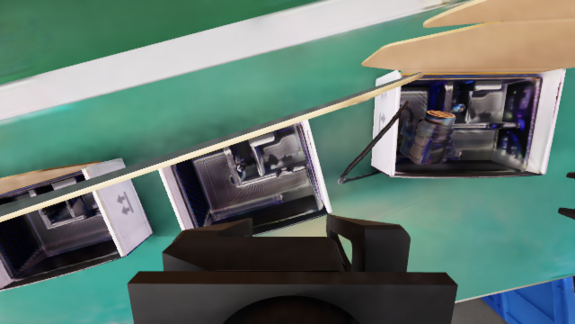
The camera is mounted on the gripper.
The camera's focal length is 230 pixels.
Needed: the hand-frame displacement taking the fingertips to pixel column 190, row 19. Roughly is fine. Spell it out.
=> twelve centimetres left, twenty centimetres up, sixteen centimetres forward
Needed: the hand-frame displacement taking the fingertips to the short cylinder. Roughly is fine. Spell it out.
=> seventeen centimetres right, seven centimetres up, nine centimetres forward
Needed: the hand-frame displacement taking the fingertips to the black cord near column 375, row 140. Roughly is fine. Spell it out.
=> seven centimetres right, six centimetres up, three centimetres forward
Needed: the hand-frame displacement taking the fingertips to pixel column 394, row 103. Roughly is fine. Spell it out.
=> eleven centimetres right, nine centimetres up, nine centimetres forward
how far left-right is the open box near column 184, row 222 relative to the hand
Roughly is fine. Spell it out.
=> twelve centimetres left
